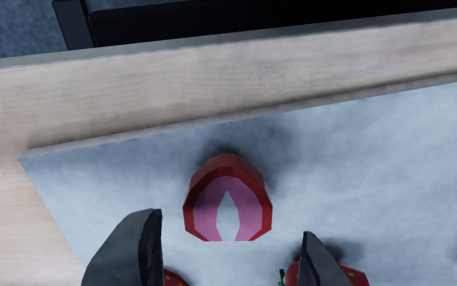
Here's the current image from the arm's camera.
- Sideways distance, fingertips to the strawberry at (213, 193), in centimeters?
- left: 0.8cm
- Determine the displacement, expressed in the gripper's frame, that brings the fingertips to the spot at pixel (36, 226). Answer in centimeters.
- left: 11.1cm, down: 2.8cm, forward: 3.8cm
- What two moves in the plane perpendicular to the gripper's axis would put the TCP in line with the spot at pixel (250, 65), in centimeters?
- right: 0.7cm, up: 6.6cm
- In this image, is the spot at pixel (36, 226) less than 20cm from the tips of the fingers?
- yep
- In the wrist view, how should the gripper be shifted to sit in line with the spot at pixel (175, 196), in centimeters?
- left: 2.9cm, up: 0.0cm
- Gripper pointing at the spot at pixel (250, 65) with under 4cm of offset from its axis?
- nope
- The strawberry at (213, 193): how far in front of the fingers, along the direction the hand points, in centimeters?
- approx. 0.7cm
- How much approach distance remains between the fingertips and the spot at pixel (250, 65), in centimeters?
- approx. 3.1cm
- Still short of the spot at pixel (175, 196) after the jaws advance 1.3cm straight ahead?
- yep
